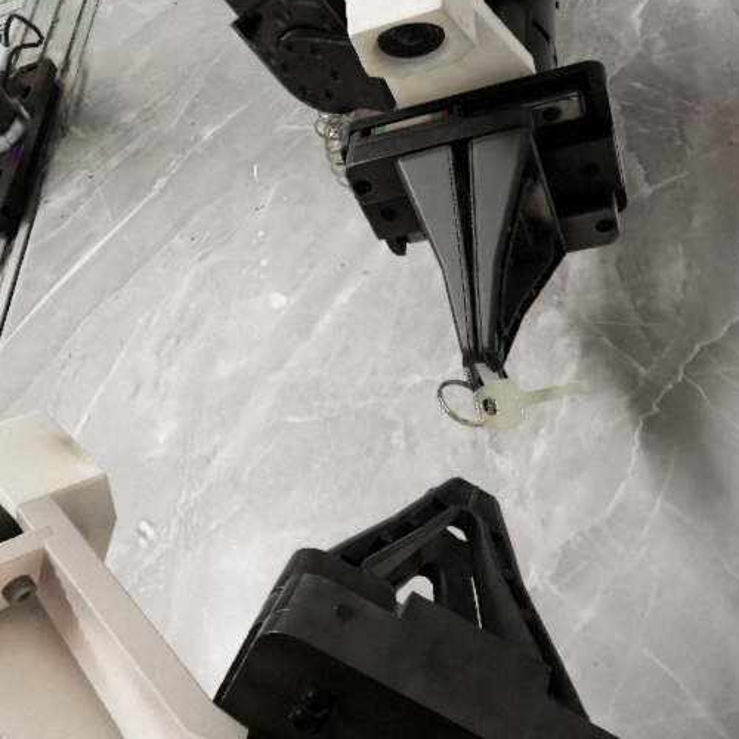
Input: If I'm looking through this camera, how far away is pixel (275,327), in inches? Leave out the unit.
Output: 18.6
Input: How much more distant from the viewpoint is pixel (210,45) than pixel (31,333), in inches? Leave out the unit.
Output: 6.3
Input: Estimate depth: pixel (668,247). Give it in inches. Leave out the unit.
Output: 16.3
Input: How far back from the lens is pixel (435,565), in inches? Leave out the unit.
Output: 9.0
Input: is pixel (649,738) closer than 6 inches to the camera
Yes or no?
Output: no
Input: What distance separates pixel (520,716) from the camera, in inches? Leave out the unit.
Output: 5.1
